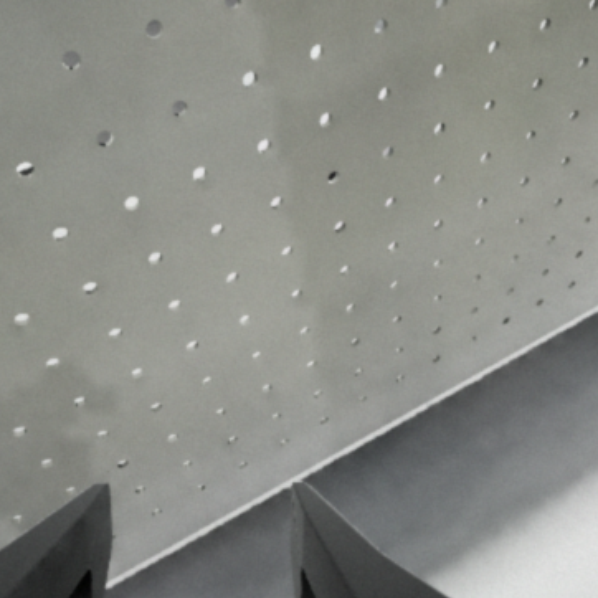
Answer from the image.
From the camera's point of view, which is nearer: the spot at pixel (x=512, y=175) or the spot at pixel (x=324, y=152)?
The closer one is the spot at pixel (x=324, y=152).
how far apart the spot at pixel (x=324, y=152) and the spot at pixel (x=313, y=537)
Use mm.
151mm
need distance the spot at pixel (x=96, y=66) to the spot at pixel (x=80, y=99)
Use mm.
Best guess: 11mm.
How far from the camera would you say the spot at pixel (x=80, y=99) is (mm)?
About 146mm.
whether the spot at pixel (x=96, y=66) is farther from the viewer than the spot at pixel (x=593, y=164)
Return a boolean.
False
Where along the depth axis is the spot at pixel (x=101, y=562), counting from the camera (mm)?
97mm from the camera.
What's the depth to the spot at pixel (x=313, y=537) (mm)?
That's 83mm.
Determine the distance from the spot at pixel (x=512, y=175) to the spot at pixel (x=101, y=562). Use mm.
Just about 244mm.
